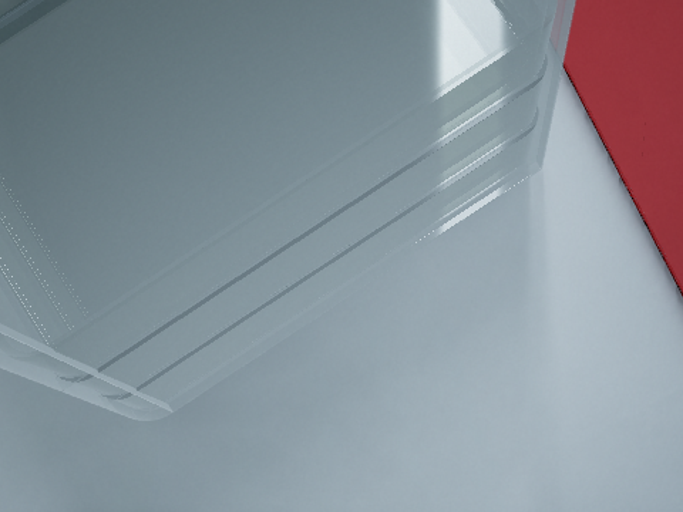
[INFO] depth of the surface at <582, 343>: 0.523 meters
[INFO] the surface at <475, 337> camera depth: 0.526 meters
[INFO] est. distance the surface at <255, 369> to the surface at <582, 343>: 0.112 meters
[INFO] the surface at <47, 404> z distance from camera: 0.534 meters
